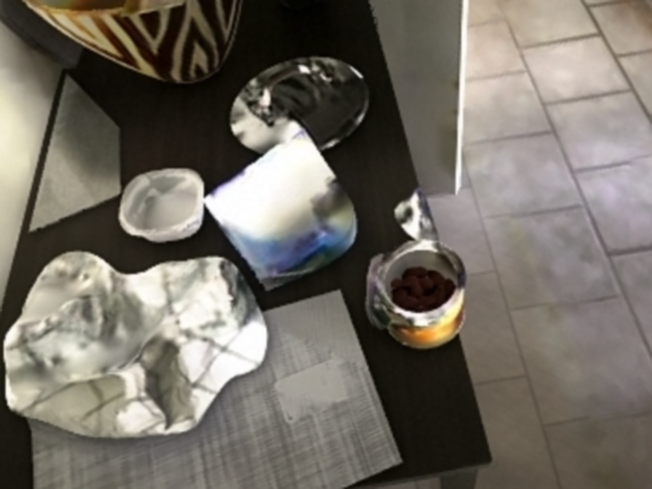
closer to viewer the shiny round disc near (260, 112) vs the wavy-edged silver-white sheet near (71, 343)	The wavy-edged silver-white sheet.
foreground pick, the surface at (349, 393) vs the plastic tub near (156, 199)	The surface at (349, 393).
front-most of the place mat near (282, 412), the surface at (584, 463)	The place mat near (282, 412).
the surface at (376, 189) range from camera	63.5 cm.
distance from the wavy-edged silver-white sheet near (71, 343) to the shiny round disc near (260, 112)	36.2 cm.
